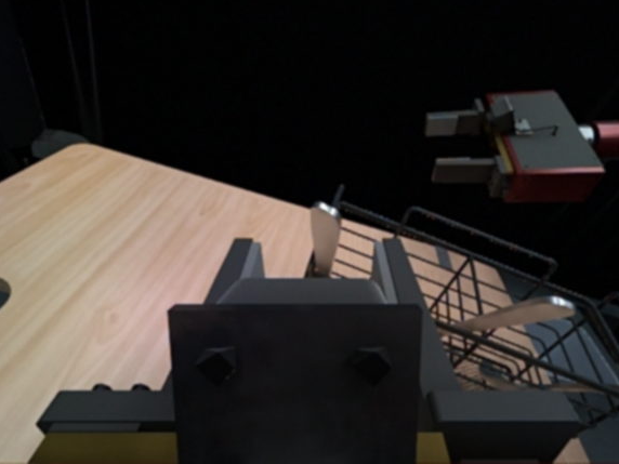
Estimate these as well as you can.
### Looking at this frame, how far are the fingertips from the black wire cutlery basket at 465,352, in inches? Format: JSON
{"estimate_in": 4.9}

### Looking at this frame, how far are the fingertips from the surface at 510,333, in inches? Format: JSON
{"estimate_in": 14.0}

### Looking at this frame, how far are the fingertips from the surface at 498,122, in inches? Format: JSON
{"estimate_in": 13.2}

